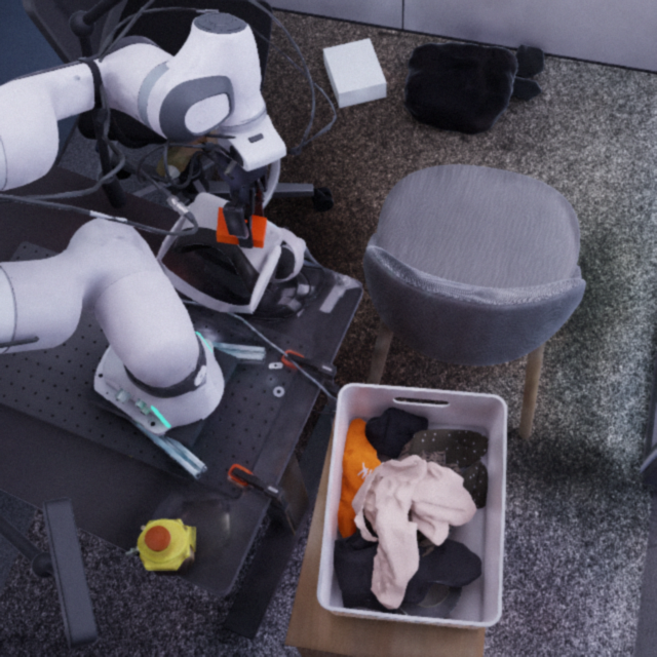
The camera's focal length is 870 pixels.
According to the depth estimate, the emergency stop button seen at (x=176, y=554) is 1.3 m from the camera.
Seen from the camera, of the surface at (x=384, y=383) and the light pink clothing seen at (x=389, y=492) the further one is the surface at (x=384, y=383).
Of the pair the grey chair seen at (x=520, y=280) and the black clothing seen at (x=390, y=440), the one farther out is the grey chair.
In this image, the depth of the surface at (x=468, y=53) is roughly 2.8 m.
